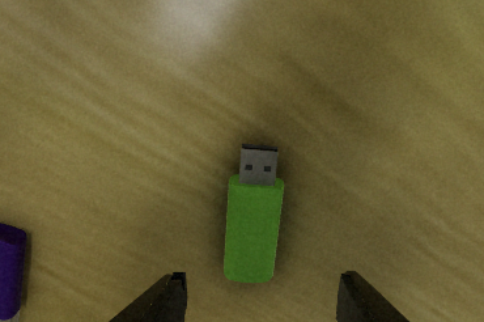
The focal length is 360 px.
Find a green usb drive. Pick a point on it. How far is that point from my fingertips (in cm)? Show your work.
Where the fingertips would meet: pixel (261, 292), depth ≈ 9.4 cm
Green usb drive: pixel (247, 212), depth ≈ 12.0 cm
Forward = object depth - fingertip depth = 12.0 - 9.4 = 2.6 cm
Right of the fingertips ≈ -0.6 cm
Down from the fingertips ≈ -1.5 cm
Total distance = √(forward² + right² + down²) = √(2.6² + (-0.6)² + (-1.5)²) = 3.1 cm
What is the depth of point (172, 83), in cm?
11.3
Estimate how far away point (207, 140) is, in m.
0.12
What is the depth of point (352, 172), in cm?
12.6
